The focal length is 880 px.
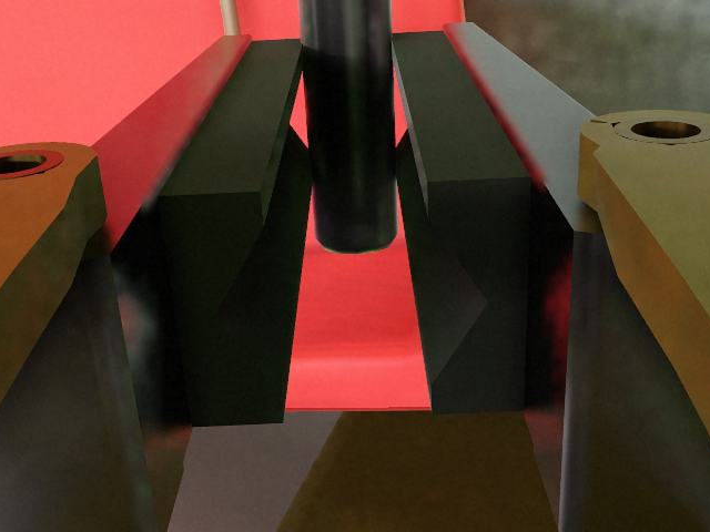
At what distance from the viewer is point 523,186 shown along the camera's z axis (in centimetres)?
6.4

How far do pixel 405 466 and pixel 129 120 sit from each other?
0.397 m

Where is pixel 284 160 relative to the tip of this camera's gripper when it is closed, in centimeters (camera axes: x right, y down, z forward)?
(-0.9, 0.9, -1.3)

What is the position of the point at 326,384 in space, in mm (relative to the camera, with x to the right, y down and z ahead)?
(-7, 28, 209)

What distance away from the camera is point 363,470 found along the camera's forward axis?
453 millimetres

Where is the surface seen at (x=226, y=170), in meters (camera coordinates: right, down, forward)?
(-0.010, -0.008, 0.069)

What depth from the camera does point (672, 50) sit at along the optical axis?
24.2cm

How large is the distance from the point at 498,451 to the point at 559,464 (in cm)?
43.1

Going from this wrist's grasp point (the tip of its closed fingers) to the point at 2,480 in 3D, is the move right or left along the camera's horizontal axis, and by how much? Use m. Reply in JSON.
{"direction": "left", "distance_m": 0.022}

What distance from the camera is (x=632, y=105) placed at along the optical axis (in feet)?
0.820

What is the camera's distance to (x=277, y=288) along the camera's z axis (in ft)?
0.278

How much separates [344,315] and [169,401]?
165mm

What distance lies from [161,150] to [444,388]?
0.030 m

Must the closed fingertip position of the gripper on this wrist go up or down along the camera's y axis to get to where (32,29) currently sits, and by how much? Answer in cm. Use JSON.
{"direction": "up", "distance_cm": 5.4}

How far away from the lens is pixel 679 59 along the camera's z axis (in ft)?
0.796

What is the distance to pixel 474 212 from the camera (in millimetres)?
65

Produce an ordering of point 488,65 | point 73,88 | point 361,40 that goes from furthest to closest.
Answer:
point 73,88
point 361,40
point 488,65

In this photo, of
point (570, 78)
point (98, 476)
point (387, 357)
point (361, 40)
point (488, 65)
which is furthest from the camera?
point (570, 78)

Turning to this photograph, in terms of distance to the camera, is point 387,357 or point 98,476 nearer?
point 98,476

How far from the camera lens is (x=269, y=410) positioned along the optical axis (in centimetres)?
7.2

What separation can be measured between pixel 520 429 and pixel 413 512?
0.338ft

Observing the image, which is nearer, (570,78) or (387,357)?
(387,357)

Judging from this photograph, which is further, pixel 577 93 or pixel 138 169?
pixel 577 93

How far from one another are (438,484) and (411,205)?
36.0cm

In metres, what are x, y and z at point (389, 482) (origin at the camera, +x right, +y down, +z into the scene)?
(0.018, 0.109, 0.444)

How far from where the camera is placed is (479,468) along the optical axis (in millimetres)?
460

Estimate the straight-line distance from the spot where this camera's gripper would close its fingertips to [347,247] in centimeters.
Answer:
2.0
